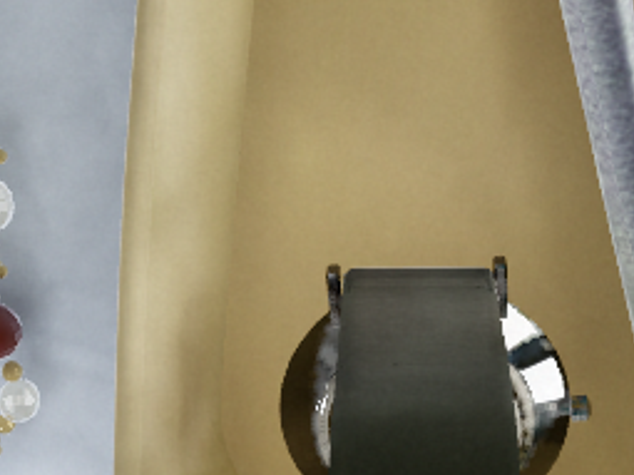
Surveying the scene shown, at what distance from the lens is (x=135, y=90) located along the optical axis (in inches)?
7.44

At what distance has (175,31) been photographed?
0.192 m

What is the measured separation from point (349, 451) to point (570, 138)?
0.302 feet

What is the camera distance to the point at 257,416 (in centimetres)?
26.2

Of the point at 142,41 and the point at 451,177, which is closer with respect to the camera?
the point at 142,41

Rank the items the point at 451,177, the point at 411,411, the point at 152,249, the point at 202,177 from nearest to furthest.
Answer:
the point at 411,411 < the point at 152,249 < the point at 202,177 < the point at 451,177

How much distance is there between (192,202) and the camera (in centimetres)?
21.8

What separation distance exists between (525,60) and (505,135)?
0.037 feet

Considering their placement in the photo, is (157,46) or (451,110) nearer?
(157,46)

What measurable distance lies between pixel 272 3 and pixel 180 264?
43 millimetres

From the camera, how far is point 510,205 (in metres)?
0.247

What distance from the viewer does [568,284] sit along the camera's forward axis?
0.251 meters

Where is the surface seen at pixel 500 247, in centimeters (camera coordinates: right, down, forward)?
(2.7, 0.1, 24.9)

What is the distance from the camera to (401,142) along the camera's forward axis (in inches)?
9.61

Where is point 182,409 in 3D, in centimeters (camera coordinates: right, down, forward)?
(-1.8, 2.3, 23.2)

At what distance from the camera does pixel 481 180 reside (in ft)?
0.806

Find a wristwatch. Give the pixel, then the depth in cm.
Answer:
(389, 389), 17.5 cm
